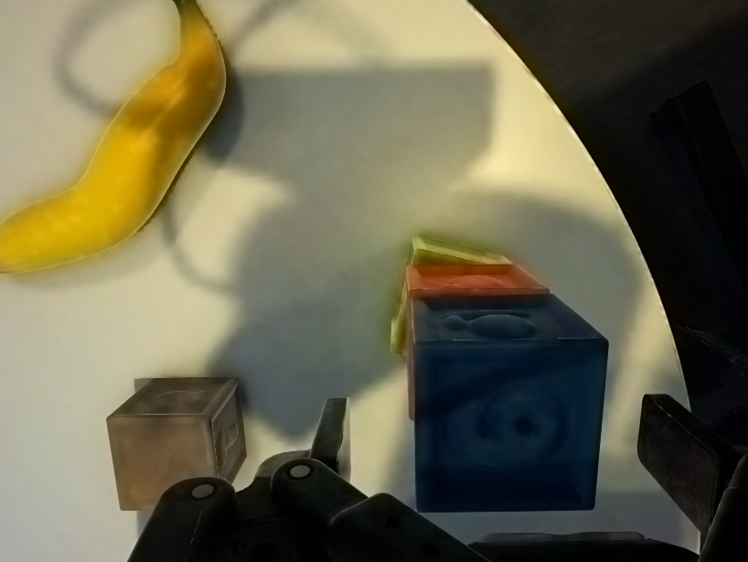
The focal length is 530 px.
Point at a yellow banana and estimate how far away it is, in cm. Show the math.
Position in the image: (116, 190)
Opposite edges: (36, 270), (211, 29)
Apparent size = √((211 − 36)² + (270 − 29)²) = 298 px
Physical size ≈ 15.3 cm
Distance from the camera = focal length × physical size ÷ apparent size = 530 × 15.3 ÷ 298 = 27.2 cm
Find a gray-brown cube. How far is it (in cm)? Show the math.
Position in the image: (210, 433)
Opposite edges: (110, 448), (244, 435)
Apparent size = √((244 − 110)² + (448 − 435)²) = 135 px
Physical size ≈ 7.5 cm
Distance from the camera = focal length × physical size ÷ apparent size = 530 × 7.5 ÷ 135 = 29.4 cm
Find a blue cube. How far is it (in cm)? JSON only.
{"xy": [475, 358], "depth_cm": 14.9}
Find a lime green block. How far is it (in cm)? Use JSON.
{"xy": [429, 254], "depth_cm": 24.9}
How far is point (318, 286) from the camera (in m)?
0.308
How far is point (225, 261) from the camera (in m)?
0.304
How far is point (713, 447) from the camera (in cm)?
12.2
